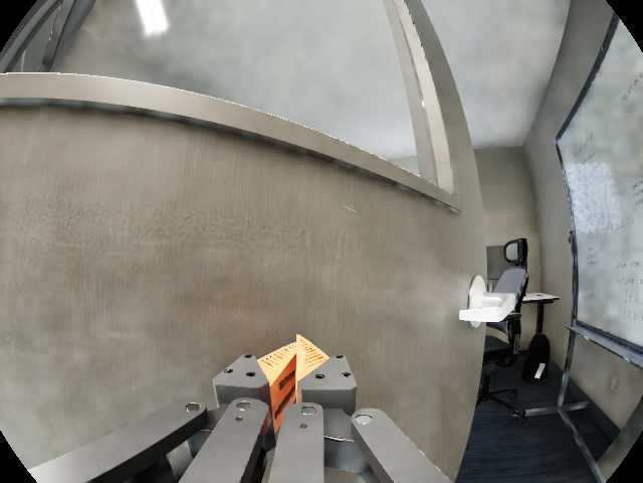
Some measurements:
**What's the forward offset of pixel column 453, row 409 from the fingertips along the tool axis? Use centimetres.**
It's 18.0 centimetres.

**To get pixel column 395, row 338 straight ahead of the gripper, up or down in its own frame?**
You'd move down.

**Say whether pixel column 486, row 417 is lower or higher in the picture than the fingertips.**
Pixel column 486, row 417 is lower in the picture.

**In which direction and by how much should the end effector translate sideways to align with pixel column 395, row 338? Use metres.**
It's 0.085 metres right.

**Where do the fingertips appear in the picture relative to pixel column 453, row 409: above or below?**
In the picture, the fingertips are above pixel column 453, row 409.

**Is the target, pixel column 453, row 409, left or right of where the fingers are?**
I'm going with right.

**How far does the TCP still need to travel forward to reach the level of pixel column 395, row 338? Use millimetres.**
Approximately 90 millimetres.

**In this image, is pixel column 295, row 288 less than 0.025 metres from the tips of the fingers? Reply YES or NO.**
NO.

